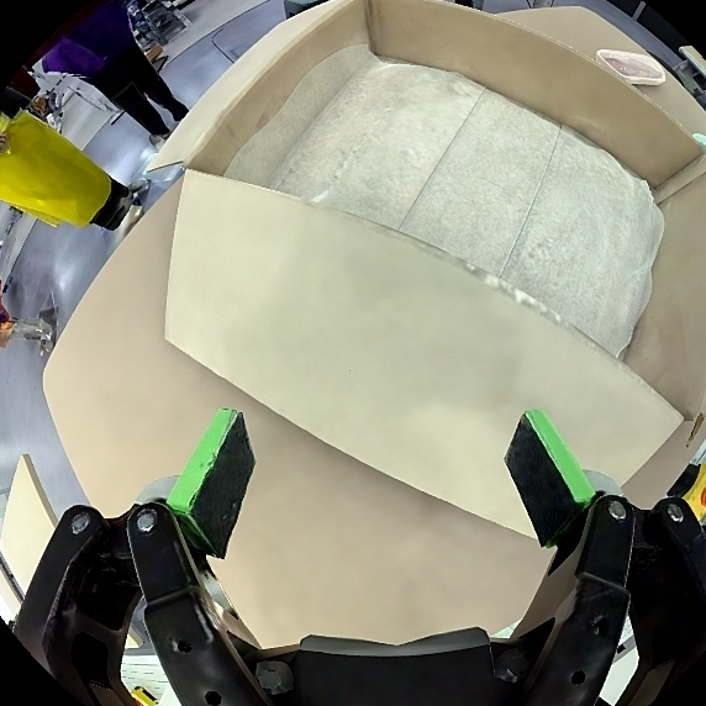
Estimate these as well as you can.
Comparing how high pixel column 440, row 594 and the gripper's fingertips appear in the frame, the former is lower.
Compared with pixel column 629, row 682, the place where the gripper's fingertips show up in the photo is higher.
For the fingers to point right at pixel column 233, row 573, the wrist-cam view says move down.
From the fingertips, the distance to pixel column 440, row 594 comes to 23.5cm.
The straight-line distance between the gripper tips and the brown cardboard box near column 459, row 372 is 6.0cm.
